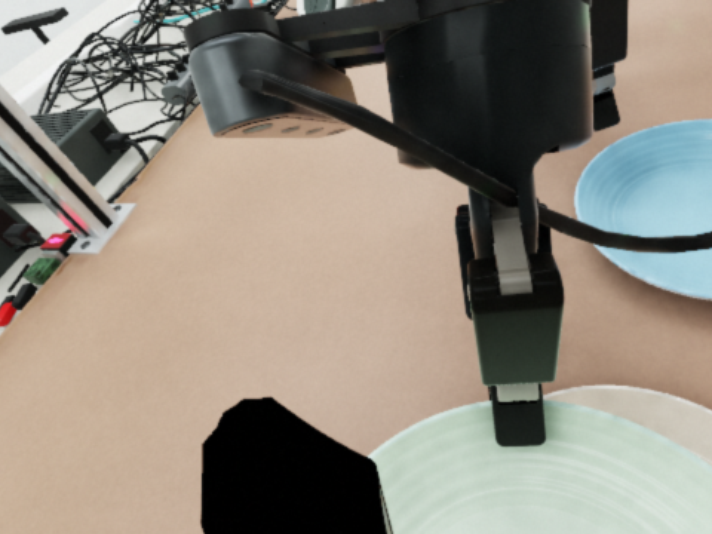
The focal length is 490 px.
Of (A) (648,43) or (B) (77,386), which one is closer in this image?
(B) (77,386)

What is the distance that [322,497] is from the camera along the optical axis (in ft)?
0.060

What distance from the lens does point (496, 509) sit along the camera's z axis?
0.692ft

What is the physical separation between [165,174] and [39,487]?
41.5 centimetres

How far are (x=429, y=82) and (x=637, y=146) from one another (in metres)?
0.351

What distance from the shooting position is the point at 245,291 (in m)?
0.484

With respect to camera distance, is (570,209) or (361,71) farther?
(361,71)

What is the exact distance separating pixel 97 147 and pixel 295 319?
49.3 centimetres

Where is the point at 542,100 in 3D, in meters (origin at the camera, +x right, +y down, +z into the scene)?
(0.059, -0.053, 0.150)

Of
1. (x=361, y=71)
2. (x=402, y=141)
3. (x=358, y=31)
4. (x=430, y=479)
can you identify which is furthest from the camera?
(x=361, y=71)

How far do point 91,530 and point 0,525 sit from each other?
8.5 centimetres

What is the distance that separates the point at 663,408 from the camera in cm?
27.3

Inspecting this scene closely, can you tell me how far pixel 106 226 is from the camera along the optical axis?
0.627 m

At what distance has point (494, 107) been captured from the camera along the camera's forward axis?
0.151 metres

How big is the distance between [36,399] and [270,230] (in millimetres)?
266

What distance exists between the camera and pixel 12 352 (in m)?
0.531

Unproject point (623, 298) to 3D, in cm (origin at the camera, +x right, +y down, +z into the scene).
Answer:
(20.1, 2.4, 35.0)

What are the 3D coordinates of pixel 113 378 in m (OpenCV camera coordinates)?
(-0.219, 0.102, 0.460)

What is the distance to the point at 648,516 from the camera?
0.187 m

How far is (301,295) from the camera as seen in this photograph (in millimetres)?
456

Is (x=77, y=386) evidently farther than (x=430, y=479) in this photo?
Yes

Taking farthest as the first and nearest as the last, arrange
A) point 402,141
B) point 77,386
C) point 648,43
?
1. point 648,43
2. point 77,386
3. point 402,141

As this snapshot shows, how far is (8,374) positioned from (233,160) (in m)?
0.341
